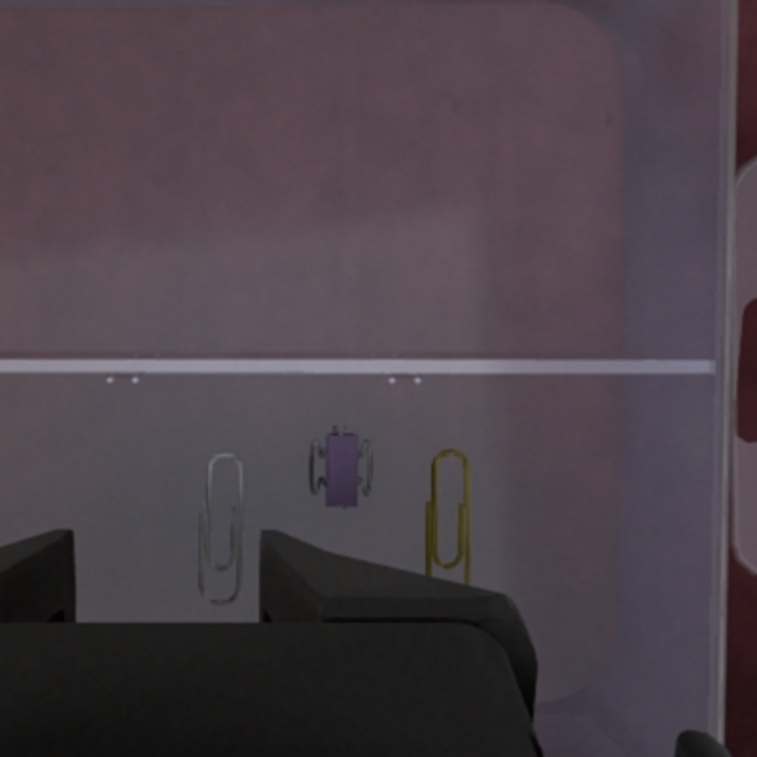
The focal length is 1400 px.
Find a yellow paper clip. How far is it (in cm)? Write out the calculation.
Location: (434, 515)
Edge pixels: (448, 450), (448, 569)
Size in the image = 569 - 450 = 119 px
Actual size ≈ 2.2 cm
Depth = focal length · actual size / size in the image = 1400 · 2.2 / 119 = 25.9 cm
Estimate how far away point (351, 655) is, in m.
0.125
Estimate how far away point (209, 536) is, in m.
0.266
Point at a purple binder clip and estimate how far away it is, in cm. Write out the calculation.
Location: (347, 494)
Edge pixels: (340, 435), (340, 506)
Size in the image = 506 - 435 = 71 px
Actual size ≈ 1.3 cm
Depth = focal length · actual size / size in the image = 1400 · 1.3 / 71 = 25.6 cm
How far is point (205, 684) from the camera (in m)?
0.123
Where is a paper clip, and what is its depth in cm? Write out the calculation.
Location: (207, 530)
Edge pixels: (221, 452), (221, 607)
Size in the image = 607 - 452 = 155 px
Actual size ≈ 2.9 cm
Depth = focal length · actual size / size in the image = 1400 · 2.9 / 155 = 26.2 cm
